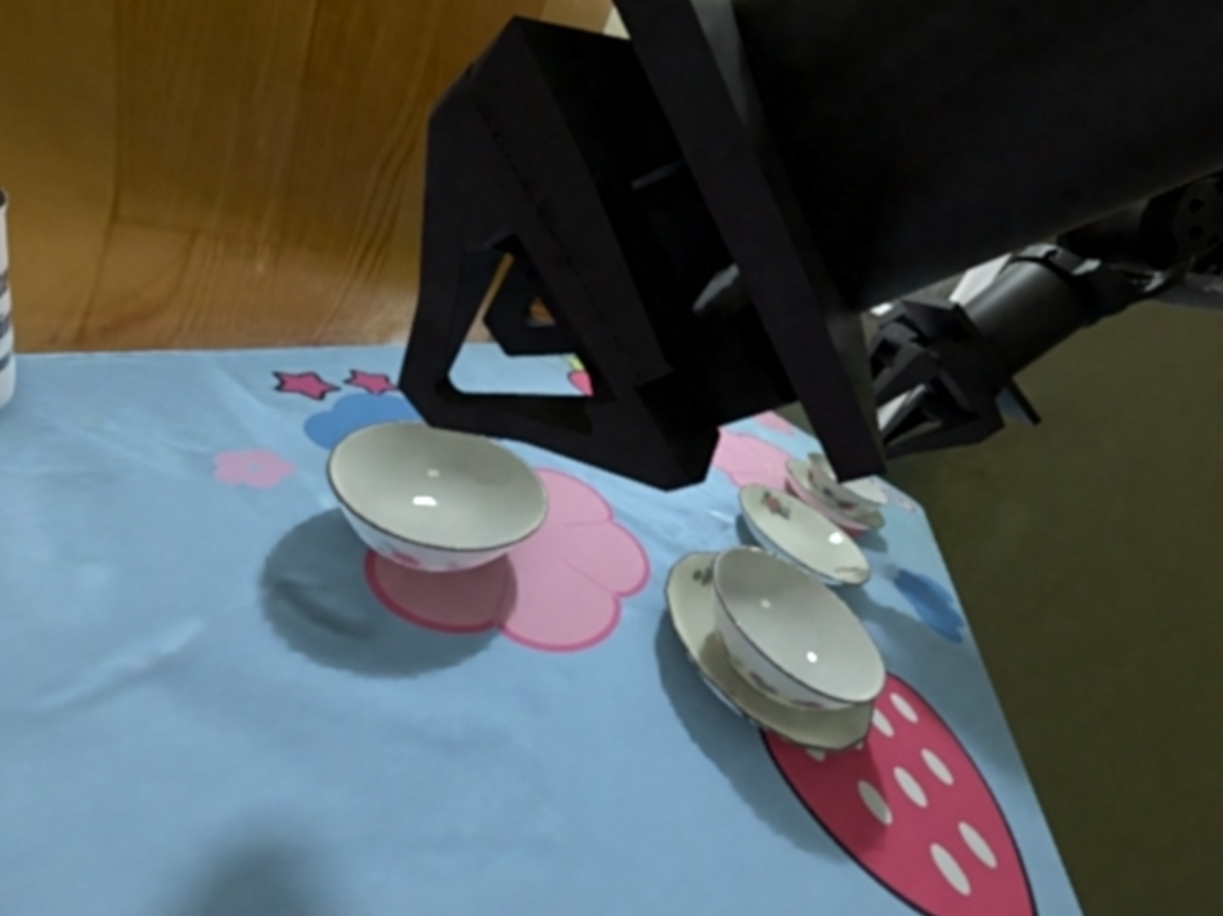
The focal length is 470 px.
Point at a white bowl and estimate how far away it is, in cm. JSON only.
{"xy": [435, 492], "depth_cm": 23.3}
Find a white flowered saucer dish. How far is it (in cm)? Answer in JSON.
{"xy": [776, 520], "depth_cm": 40.2}
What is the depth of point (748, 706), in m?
0.208
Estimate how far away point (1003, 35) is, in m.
0.049
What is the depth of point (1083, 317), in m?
0.281
